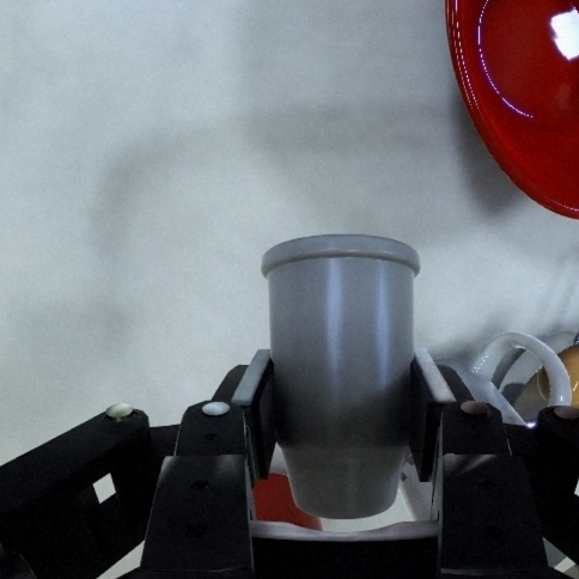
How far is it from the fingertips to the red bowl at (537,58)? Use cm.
About 18.8 centimetres.
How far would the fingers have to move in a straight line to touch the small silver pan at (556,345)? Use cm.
About 18.8 centimetres.
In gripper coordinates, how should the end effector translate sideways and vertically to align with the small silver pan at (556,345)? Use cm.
Right: 14.1 centimetres, down: 3.7 centimetres.
